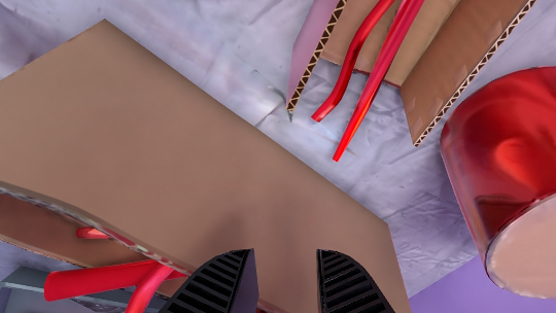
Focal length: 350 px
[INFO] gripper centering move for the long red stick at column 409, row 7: Right by 68 millimetres, up by 68 millimetres
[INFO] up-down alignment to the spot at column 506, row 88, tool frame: Up by 8 millimetres
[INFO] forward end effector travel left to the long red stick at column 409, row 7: 141 millimetres
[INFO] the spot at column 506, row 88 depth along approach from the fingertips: 159 millimetres
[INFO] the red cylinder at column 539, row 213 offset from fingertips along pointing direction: 72 millimetres
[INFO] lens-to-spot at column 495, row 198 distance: 227 millimetres
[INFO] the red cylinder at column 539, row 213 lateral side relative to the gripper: Right
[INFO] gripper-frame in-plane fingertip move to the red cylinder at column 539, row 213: Right by 139 millimetres, down by 37 millimetres
